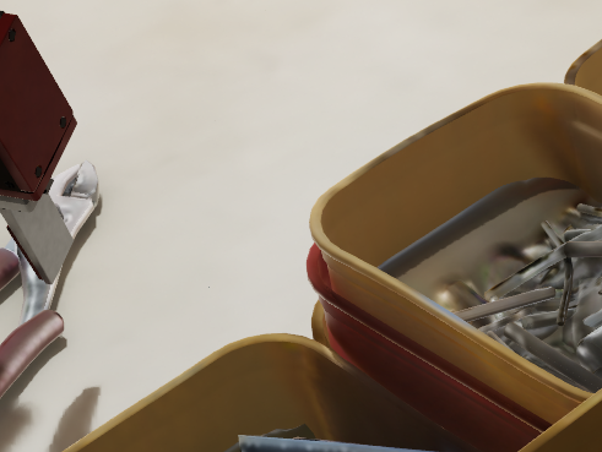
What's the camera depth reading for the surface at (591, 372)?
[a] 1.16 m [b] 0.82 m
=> a
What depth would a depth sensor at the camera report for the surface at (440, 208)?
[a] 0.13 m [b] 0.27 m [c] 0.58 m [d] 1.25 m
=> d
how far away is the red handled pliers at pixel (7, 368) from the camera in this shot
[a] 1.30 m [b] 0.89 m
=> a
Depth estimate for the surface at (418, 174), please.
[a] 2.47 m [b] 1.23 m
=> b
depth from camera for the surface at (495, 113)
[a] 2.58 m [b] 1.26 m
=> b
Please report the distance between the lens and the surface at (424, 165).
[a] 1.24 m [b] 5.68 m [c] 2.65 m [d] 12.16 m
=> a
